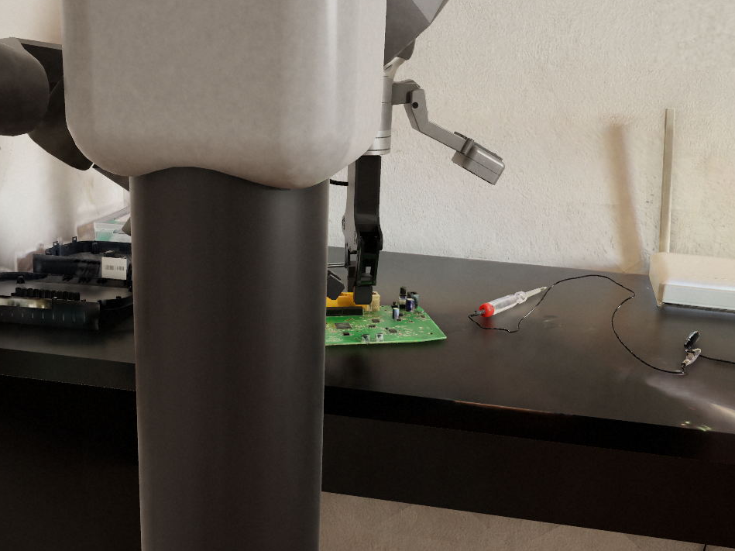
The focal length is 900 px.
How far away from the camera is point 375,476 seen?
1.20m

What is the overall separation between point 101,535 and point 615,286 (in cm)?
73.6

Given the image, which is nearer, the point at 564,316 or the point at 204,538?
the point at 204,538

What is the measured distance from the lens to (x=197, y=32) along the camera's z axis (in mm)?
497

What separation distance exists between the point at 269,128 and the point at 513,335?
0.44m

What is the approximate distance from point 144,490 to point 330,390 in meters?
0.18

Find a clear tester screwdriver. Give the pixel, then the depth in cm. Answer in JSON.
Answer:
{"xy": [488, 307], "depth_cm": 91.3}

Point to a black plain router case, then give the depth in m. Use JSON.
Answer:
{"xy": [16, 294], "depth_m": 0.882}

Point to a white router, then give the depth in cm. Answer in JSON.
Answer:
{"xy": [688, 284], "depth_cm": 95.0}

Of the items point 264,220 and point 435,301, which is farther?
point 435,301

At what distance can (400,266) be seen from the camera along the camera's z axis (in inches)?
43.01

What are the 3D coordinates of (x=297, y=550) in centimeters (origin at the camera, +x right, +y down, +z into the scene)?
(-4.9, 19.0, 62.4)

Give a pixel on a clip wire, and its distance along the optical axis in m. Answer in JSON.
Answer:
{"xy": [693, 356], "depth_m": 0.815}

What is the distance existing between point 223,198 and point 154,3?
0.12m

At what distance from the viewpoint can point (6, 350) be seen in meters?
0.78

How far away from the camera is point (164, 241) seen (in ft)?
1.80

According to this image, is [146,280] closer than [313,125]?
No

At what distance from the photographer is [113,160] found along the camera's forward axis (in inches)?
21.12

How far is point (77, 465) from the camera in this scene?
1110 mm

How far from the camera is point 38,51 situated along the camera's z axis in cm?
71.0

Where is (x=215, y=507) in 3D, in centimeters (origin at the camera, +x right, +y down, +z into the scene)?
(-9.9, 15.1, 58.7)
